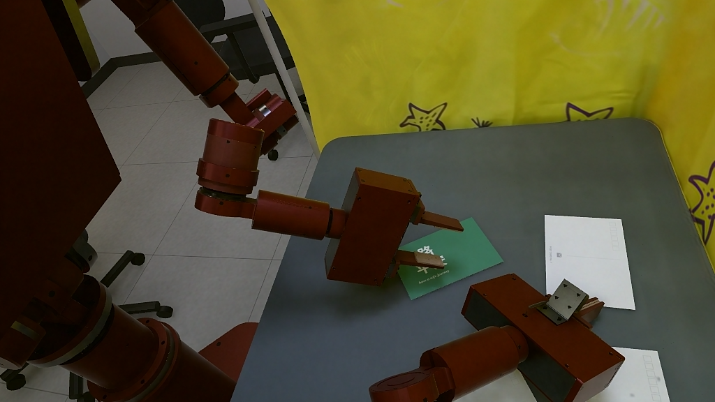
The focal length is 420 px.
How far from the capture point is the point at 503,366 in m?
0.386

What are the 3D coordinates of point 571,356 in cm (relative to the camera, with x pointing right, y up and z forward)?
(20.2, -14.7, 39.5)

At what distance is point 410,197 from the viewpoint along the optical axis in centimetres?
48.3

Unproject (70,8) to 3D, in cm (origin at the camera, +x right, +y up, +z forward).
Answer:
(-26.7, 17.9, 38.9)

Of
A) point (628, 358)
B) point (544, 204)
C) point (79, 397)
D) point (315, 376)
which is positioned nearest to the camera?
point (628, 358)

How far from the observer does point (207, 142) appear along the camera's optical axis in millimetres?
448

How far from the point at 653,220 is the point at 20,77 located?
744 millimetres

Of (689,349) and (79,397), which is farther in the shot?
(79,397)

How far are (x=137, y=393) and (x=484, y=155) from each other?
0.677m

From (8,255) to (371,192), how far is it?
0.355 m

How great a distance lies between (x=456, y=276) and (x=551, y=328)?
0.180 meters

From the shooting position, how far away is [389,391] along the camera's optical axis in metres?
0.332

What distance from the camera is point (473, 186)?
70.1 centimetres

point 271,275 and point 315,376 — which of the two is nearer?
point 315,376

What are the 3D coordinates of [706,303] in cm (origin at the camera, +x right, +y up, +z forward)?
(41.4, -12.2, 49.4)

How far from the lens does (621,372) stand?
1.534ft

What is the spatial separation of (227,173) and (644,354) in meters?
0.506

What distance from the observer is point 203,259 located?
1.771 metres

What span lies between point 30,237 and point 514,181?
645 millimetres

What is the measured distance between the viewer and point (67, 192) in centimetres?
44.2

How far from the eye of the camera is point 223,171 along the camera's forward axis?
43.8 centimetres

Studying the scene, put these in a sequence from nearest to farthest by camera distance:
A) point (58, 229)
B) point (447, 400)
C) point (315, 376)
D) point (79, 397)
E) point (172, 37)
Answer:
point (447, 400)
point (58, 229)
point (315, 376)
point (172, 37)
point (79, 397)

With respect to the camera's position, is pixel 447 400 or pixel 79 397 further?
pixel 79 397
